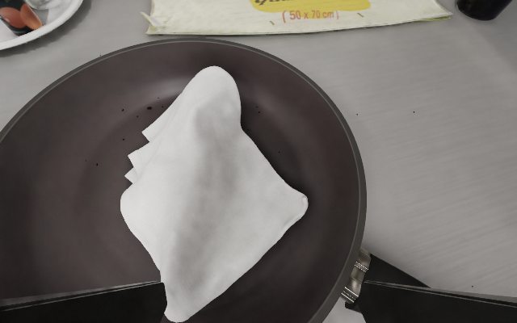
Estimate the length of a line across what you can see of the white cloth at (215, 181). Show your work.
Real size ~ 13.8 cm
Endpoints: (132, 233), (261, 153)
Apparent size = sqrt((261 - 132)**2 + (233 - 153)**2) = 152 px
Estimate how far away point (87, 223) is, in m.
0.218
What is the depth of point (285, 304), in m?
0.181
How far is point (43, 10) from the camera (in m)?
0.360
